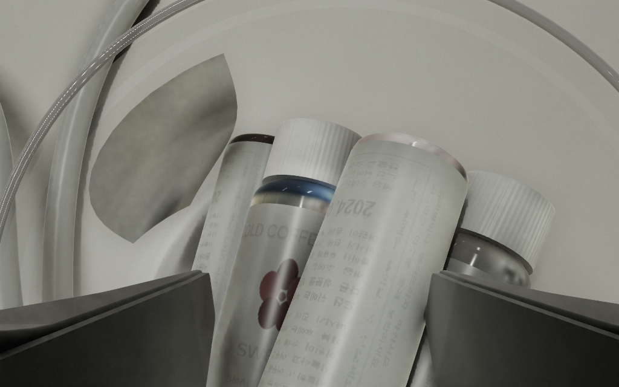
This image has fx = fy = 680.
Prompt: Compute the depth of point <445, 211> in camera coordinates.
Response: about 122 mm

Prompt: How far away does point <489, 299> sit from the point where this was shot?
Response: about 79 mm

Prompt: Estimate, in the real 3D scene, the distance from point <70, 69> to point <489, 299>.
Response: about 157 mm

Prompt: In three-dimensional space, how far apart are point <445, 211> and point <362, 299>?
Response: about 23 mm

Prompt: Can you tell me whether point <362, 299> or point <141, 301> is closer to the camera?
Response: point <141, 301>

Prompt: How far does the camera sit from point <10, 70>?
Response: about 197 mm

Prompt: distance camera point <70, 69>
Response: about 198 mm

